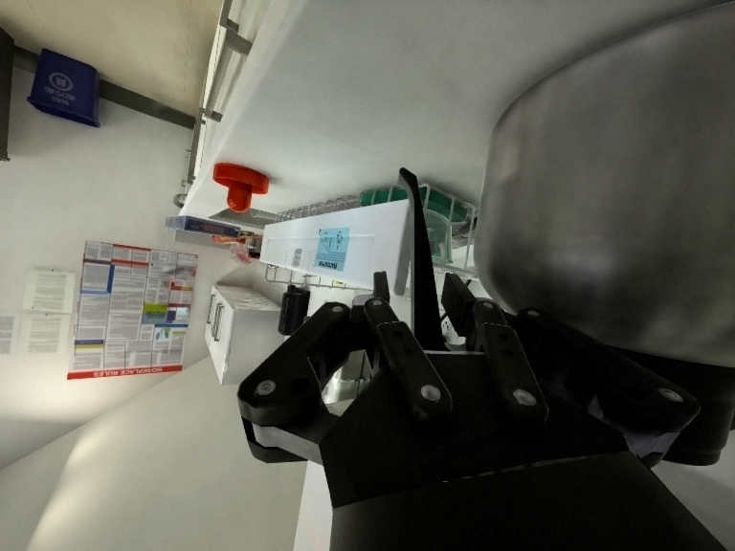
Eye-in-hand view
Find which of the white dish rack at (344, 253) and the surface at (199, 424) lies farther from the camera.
surface at (199, 424)
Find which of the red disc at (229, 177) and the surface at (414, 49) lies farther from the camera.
red disc at (229, 177)
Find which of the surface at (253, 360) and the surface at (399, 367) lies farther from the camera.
surface at (253, 360)
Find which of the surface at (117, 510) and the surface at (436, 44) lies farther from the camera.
surface at (117, 510)
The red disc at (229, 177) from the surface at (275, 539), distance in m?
1.218
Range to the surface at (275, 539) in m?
0.951
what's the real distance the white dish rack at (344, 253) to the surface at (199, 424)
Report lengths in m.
1.839
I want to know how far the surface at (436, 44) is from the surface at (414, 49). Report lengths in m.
0.011
